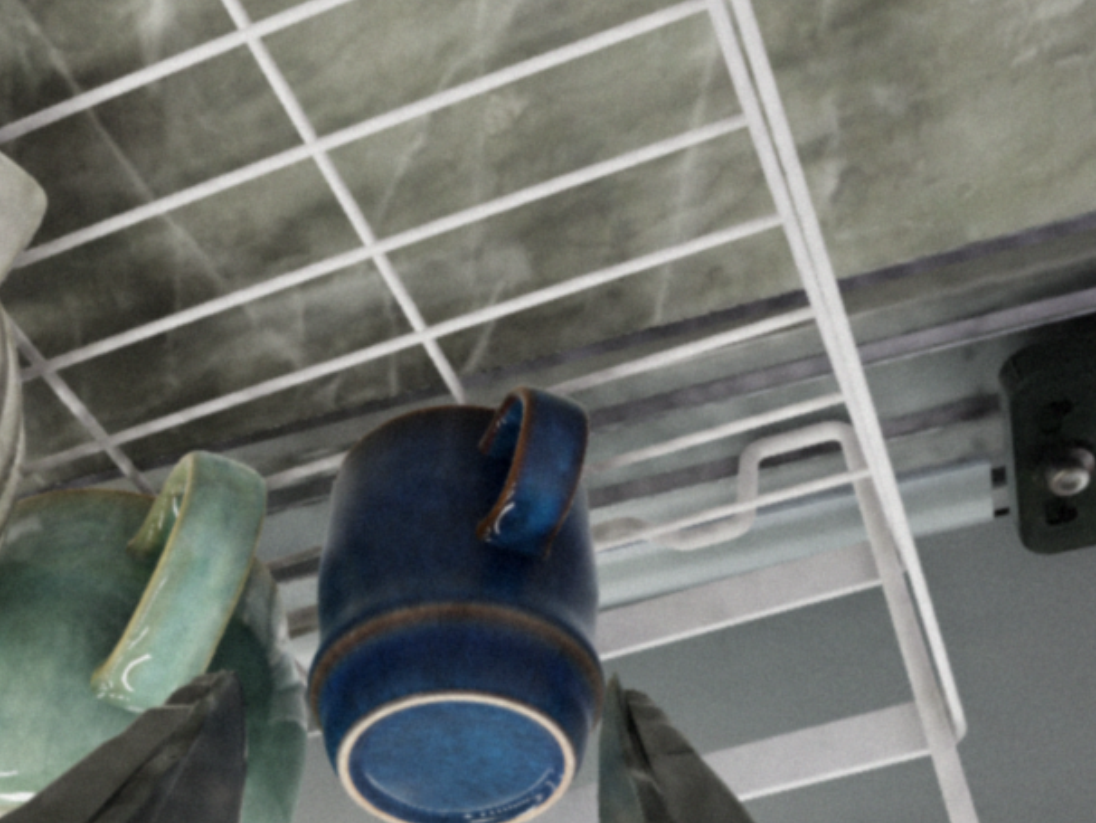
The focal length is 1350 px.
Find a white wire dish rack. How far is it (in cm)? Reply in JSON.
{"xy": [883, 738], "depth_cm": 31.0}
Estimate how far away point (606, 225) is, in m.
0.34
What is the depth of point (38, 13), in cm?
30.3
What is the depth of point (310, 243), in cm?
34.5
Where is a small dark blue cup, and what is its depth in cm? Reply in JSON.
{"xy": [467, 563], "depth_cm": 28.1}
